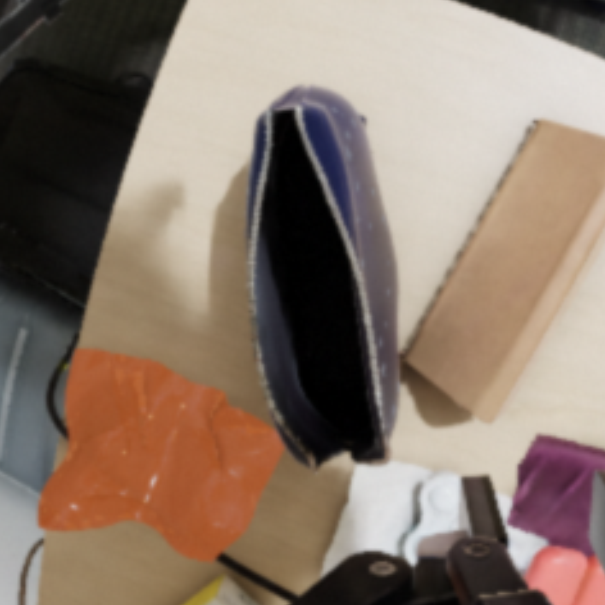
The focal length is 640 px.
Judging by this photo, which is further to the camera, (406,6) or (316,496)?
(316,496)

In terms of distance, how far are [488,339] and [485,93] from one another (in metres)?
0.147

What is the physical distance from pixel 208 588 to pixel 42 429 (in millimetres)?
714

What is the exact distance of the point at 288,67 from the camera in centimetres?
36.7

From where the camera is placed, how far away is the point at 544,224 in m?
0.313

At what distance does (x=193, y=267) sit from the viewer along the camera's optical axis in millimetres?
389

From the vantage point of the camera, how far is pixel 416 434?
0.382 m

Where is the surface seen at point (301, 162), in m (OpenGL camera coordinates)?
(-0.002, 0.079, -0.360)

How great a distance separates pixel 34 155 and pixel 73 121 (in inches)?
3.34

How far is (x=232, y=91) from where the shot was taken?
0.374 meters

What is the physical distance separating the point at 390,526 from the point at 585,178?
24.2cm

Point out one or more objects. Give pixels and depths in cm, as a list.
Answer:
- brown elongated block (555, 219): 30.8 cm
- navy pouch (296, 185): 36.2 cm
- orange bag (198, 455): 35.6 cm

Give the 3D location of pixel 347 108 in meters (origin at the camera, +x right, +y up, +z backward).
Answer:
(0.019, 0.091, -0.292)

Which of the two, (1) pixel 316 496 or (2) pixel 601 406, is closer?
(2) pixel 601 406

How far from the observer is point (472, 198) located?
0.361m

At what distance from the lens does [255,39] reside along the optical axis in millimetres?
368

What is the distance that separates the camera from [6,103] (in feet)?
3.271
